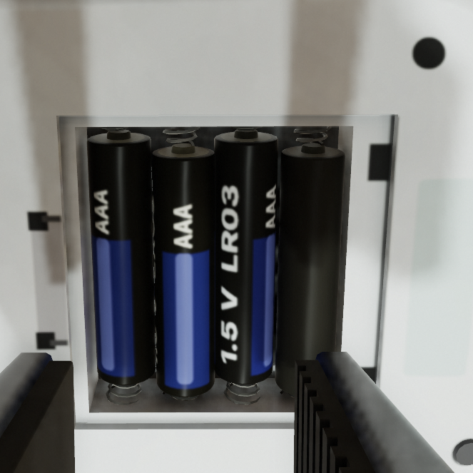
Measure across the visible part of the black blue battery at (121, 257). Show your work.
Physical size ≈ 1.0 cm
Opposite edges: (92, 258), (153, 256)
Size in pixels = √((153 − 92)² + (258 − 256)²) = 61 px
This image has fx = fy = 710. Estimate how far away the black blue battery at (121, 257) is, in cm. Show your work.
Depth = focal length × physical size ÷ size in pixels = 710 × 1.0 ÷ 61 = 11.6 cm
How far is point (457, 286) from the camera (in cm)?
11.5
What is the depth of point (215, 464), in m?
0.12
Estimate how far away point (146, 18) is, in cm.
10.4
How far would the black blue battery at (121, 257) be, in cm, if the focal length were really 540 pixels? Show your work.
Depth = focal length × physical size ÷ size in pixels = 540 × 1.0 ÷ 61 = 8.9 cm
